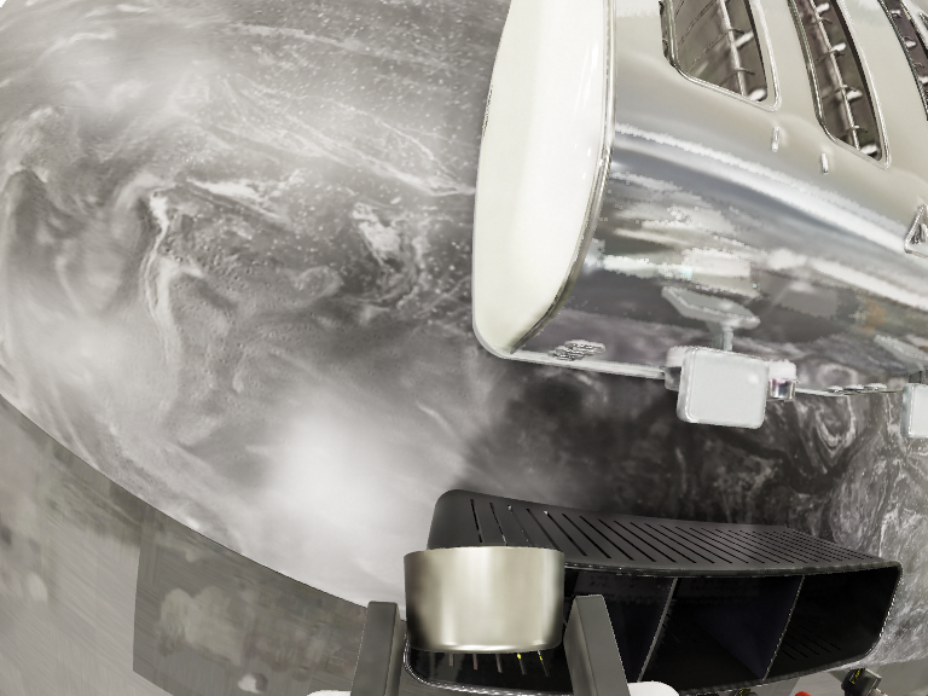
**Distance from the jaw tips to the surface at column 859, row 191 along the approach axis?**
approximately 2.4 centimetres

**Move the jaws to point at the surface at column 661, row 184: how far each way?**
3.9 centimetres right and 10.6 centimetres up

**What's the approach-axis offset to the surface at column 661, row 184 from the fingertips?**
approximately 2.4 centimetres

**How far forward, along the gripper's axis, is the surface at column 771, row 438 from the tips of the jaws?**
approximately 14.7 centimetres

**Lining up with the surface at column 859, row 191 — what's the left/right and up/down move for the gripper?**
10.8 centimetres right and 11.4 centimetres up

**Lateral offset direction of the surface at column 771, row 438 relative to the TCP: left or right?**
right

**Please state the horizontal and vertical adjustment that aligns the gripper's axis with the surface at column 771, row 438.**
20.4 centimetres right and 4.1 centimetres down

